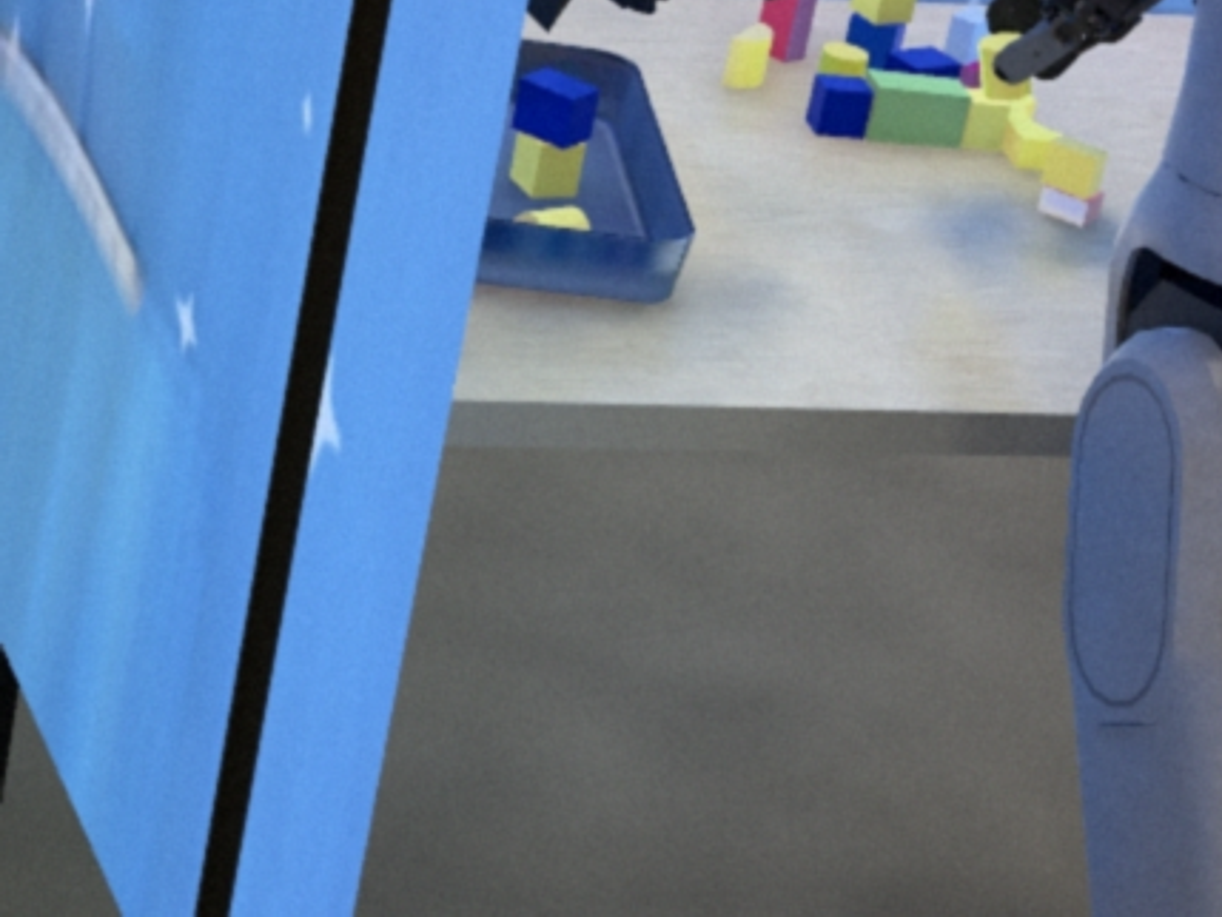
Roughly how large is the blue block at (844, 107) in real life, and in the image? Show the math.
Physical size ≈ 3.7 cm
Opposite edges: (809, 103), (871, 110)
Size in pixels = √((871 - 809)² + (110 - 103)²) = 62 px
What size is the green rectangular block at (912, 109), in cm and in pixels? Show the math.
Physical size ≈ 6.1 cm
Opposite edges: (871, 105), (968, 115)
Size in pixels = √((968 - 871)² + (115 - 105)²) = 98 px
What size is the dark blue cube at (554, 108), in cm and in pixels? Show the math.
Physical size ≈ 4.3 cm
Opposite edges: (518, 94), (591, 123)
Size in pixels = √((591 - 518)² + (123 - 94)²) = 79 px
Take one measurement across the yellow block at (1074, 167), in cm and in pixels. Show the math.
Physical size ≈ 3.5 cm
Opposite edges: (1045, 156), (1102, 178)
Size in pixels = √((1102 - 1045)² + (178 - 156)²) = 61 px
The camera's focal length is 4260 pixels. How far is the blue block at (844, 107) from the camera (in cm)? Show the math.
Depth = focal length × physical size / size in pixels = 4260 × 3.7 / 62 = 254.2 cm
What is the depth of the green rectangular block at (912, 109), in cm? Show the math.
Depth = focal length × physical size / size in pixels = 4260 × 6.1 / 98 = 265.2 cm
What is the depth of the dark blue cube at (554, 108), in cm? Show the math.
Depth = focal length × physical size / size in pixels = 4260 × 4.3 / 79 = 231.9 cm
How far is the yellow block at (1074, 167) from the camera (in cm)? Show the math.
Depth = focal length × physical size / size in pixels = 4260 × 3.5 / 61 = 244.4 cm
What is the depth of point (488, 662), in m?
3.40
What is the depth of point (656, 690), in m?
3.41
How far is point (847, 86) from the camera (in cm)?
251.4
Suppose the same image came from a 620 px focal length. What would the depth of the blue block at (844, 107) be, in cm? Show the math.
Depth = focal length × physical size / size in pixels = 620 × 3.7 / 62 = 37.0 cm
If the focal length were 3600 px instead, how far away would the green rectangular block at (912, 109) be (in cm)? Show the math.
Depth = focal length × physical size / size in pixels = 3600 × 6.1 / 98 = 224.1 cm
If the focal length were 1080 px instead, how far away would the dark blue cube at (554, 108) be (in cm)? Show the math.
Depth = focal length × physical size / size in pixels = 1080 × 4.3 / 79 = 58.8 cm
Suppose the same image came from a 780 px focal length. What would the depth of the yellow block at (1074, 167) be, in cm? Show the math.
Depth = focal length × physical size / size in pixels = 780 × 3.5 / 61 = 44.8 cm
